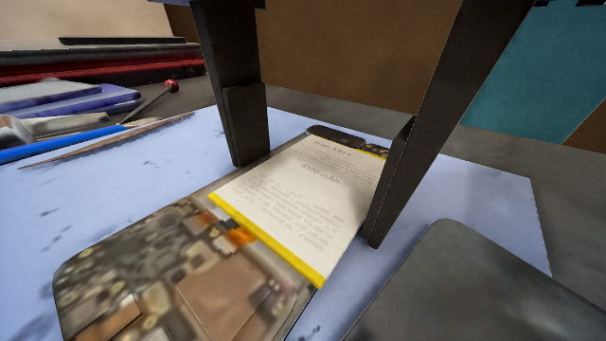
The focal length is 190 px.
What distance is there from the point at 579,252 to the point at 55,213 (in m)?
0.22

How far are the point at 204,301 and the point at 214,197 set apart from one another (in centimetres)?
4.1

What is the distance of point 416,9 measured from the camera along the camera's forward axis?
3.249 feet

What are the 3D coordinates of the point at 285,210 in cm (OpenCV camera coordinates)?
(-0.7, 1.7, 7.7)

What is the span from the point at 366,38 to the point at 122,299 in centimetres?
148.7

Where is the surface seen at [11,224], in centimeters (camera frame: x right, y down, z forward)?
(-11.7, 2.2, 7.5)

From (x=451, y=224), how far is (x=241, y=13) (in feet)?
0.38

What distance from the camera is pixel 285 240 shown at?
0.218 ft

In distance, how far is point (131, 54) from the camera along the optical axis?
0.851 feet

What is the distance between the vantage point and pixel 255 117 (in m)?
0.10

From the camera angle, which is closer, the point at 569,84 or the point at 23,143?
the point at 23,143

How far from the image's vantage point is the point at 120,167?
0.11m

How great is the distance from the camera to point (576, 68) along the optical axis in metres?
0.26

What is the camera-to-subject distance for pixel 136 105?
0.643 ft

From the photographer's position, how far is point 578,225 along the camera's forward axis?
9.0cm

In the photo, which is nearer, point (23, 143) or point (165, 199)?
point (165, 199)

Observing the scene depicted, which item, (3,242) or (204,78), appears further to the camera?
(204,78)
